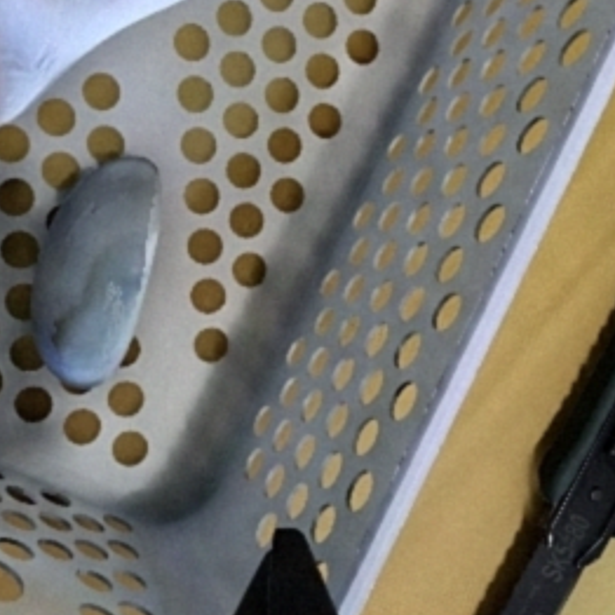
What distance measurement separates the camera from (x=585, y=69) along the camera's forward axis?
0.630ft

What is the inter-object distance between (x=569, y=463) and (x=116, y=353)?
0.14 meters

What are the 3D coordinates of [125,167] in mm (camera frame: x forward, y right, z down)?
(239, -47, -36)

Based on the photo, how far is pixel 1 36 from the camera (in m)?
0.22

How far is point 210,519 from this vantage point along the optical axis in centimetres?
24.7

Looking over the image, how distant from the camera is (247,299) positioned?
259 millimetres

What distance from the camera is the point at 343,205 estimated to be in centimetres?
26.4

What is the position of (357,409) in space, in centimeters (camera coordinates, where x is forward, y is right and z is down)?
(20.9, 1.1, 2.3)

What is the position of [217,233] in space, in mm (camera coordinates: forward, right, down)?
(256, -25, -20)

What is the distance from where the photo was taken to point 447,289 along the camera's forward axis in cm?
20.0

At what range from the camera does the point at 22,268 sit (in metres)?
0.24

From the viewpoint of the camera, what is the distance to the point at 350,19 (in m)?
0.26

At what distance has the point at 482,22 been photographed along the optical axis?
0.24 m
